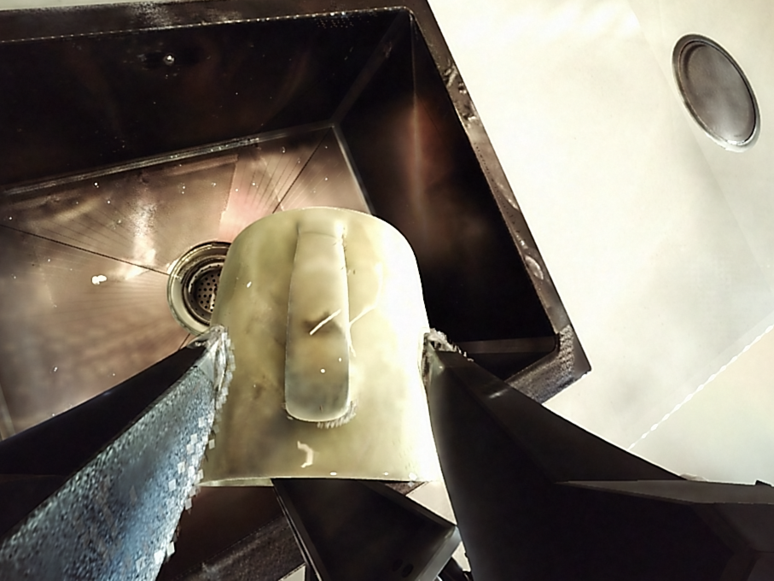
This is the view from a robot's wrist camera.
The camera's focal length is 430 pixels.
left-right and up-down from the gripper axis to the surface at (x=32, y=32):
Left 197 millimetres, then up 98 millimetres
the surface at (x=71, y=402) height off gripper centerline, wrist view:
Down 223 millimetres
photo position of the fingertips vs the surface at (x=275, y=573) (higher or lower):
Higher
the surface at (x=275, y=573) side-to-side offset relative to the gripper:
Left 35 millimetres
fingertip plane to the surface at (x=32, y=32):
219 millimetres
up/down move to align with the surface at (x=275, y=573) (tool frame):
Down 210 millimetres
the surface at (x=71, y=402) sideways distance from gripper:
Left 258 millimetres
